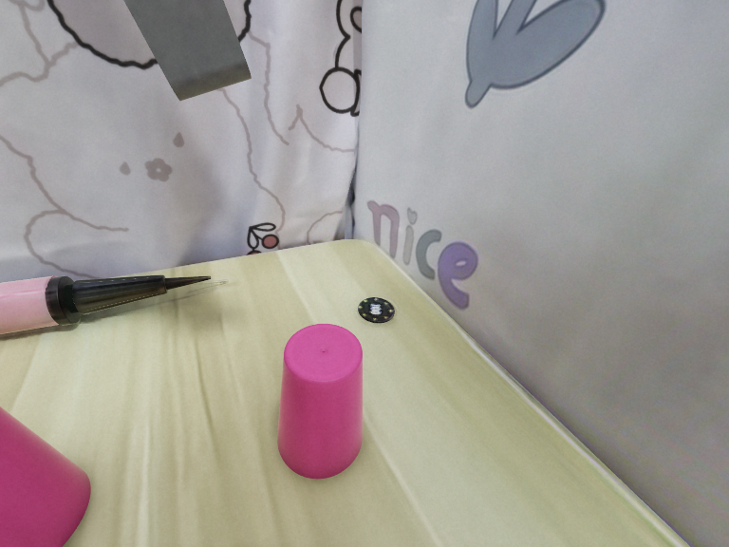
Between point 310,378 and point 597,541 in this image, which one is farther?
point 597,541

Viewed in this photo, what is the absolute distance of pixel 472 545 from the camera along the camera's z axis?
18.0 centimetres

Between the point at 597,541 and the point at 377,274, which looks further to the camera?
the point at 377,274

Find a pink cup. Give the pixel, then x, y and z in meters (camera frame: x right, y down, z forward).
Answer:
(327, 359), at (-0.020, 0.046, 0.172)

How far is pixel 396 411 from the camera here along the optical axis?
0.24 meters

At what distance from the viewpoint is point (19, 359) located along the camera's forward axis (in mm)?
250

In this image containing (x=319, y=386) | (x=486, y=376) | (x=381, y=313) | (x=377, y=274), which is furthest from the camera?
(x=377, y=274)

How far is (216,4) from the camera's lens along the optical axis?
127 millimetres

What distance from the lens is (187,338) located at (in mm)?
283

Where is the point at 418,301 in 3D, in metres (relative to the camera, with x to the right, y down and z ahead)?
(0.060, 0.031, 0.359)

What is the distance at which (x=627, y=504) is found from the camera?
0.20 meters

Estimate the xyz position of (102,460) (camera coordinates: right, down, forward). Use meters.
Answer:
(-0.162, 0.115, 0.198)

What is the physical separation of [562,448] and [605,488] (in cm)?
3.0

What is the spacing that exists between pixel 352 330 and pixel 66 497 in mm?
213

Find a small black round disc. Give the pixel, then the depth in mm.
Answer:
(366, 308), 335 mm

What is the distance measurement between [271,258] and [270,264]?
13 mm

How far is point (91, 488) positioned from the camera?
185 millimetres

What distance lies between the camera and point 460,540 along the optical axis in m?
0.18

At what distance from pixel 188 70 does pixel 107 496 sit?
0.755 ft
